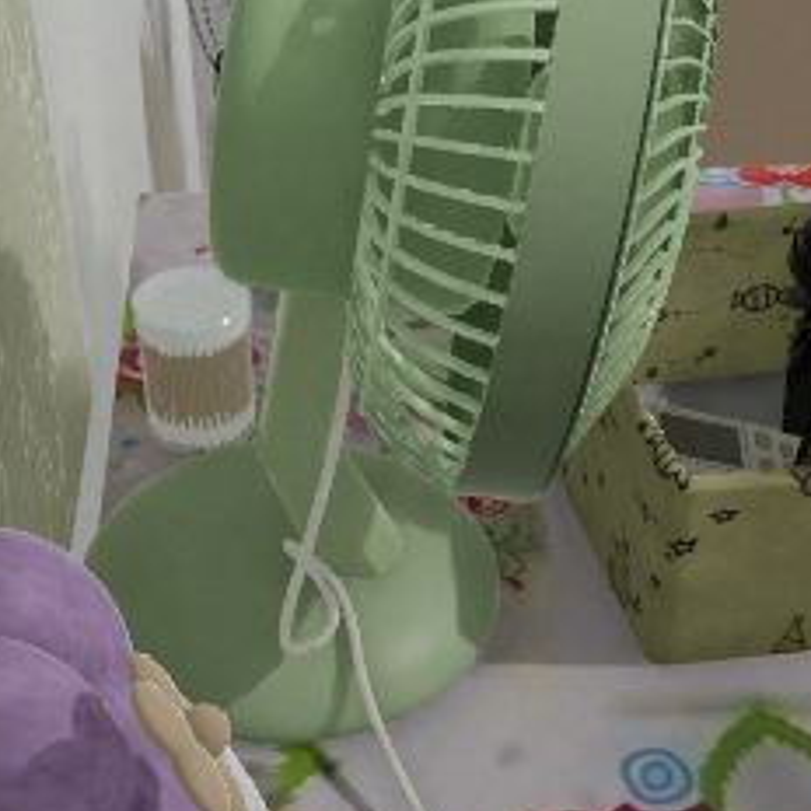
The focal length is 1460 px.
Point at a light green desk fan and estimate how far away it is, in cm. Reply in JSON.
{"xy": [554, 239], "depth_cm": 37.5}
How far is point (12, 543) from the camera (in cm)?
34.7
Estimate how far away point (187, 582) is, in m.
0.61
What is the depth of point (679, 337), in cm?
73.4
